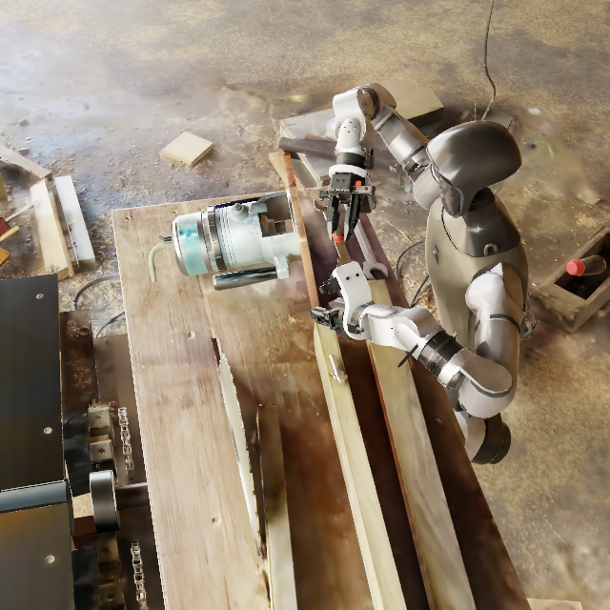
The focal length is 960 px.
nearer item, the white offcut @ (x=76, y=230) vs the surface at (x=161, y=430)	The surface at (x=161, y=430)
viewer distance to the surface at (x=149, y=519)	156 cm
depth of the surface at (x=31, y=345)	170 cm
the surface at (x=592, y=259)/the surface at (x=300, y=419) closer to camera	The surface at (x=300, y=419)
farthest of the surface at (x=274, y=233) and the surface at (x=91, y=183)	The surface at (x=91, y=183)
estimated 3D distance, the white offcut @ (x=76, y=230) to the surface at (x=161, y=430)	170 cm
